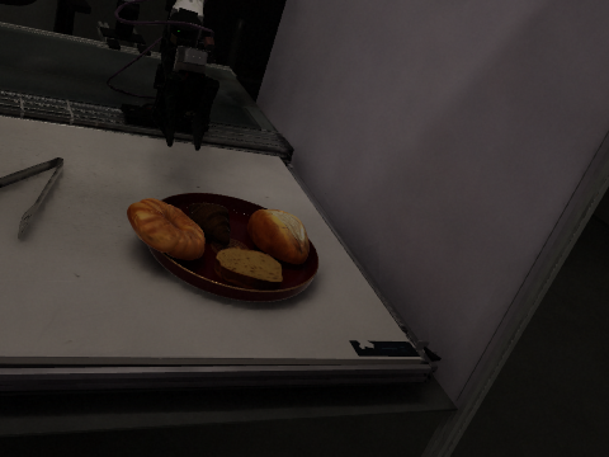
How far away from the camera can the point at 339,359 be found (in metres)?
0.98

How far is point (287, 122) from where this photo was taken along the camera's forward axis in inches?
67.34

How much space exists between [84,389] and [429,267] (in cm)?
61.6

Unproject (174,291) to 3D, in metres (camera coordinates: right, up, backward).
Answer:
(-0.195, -0.094, -0.992)

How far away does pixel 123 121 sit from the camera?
1487mm

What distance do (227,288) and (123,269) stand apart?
0.16m

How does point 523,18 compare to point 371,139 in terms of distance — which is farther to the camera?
point 371,139

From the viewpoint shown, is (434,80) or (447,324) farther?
(434,80)

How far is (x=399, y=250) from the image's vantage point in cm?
125.0

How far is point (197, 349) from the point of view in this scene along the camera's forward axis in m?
0.90

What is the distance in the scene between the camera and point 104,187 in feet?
3.92

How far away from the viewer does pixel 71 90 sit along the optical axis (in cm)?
152.8

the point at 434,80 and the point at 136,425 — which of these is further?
the point at 434,80

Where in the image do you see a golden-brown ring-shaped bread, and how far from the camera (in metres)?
(156, 216), 1.011 metres

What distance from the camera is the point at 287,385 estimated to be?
957mm

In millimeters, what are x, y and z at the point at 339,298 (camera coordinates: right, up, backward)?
(58, -118, -1122)

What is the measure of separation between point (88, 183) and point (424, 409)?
2.290 ft

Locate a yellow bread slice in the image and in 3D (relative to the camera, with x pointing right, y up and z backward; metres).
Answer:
(269, 277), at (-0.055, -0.077, -1.054)

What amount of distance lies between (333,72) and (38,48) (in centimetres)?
78.4
